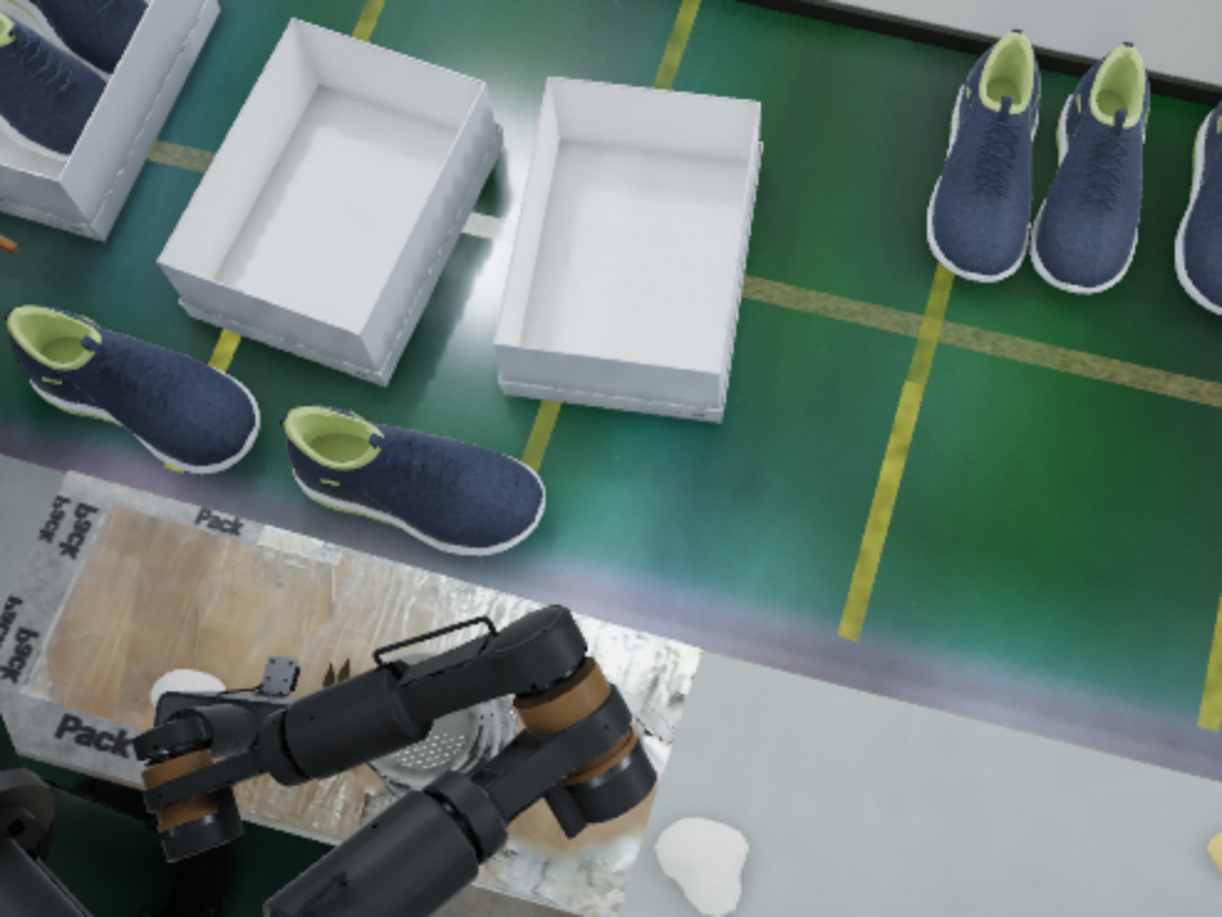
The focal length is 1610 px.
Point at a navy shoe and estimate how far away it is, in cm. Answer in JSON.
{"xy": [1076, 234], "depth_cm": 164.7}
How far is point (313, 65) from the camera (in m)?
1.755
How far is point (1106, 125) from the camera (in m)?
1.638
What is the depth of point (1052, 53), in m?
1.768
